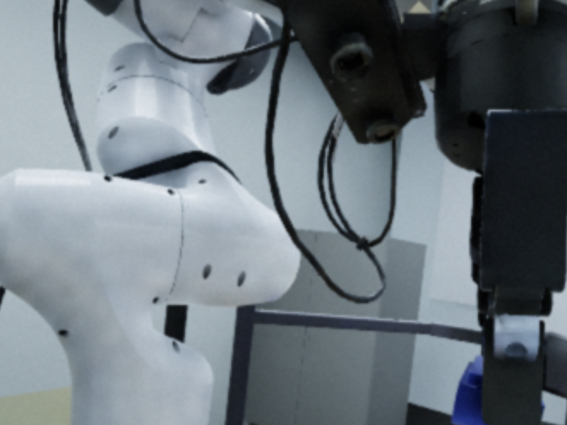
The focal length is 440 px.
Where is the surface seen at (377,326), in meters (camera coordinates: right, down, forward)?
(0.190, 0.227, 0.832)

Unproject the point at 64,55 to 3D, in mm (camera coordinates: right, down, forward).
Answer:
(-231, -174, 662)

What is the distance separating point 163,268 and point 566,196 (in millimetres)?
351

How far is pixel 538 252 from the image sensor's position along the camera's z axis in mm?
118

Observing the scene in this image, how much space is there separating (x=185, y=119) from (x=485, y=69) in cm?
40.1

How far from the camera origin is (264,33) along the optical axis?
0.650m

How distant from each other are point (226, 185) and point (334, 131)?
0.147m

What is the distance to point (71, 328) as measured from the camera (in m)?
0.408

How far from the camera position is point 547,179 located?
12.0 cm

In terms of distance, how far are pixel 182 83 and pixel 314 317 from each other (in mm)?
453

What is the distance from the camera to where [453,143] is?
0.650 feet

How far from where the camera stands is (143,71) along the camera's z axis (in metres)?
0.572

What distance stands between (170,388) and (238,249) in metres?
0.133

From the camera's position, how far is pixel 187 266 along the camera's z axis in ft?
1.391

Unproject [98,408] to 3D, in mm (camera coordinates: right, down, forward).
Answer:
(-140, 166, 408)

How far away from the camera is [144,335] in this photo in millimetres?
411

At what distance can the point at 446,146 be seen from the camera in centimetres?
20.3

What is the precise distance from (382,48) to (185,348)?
0.347m
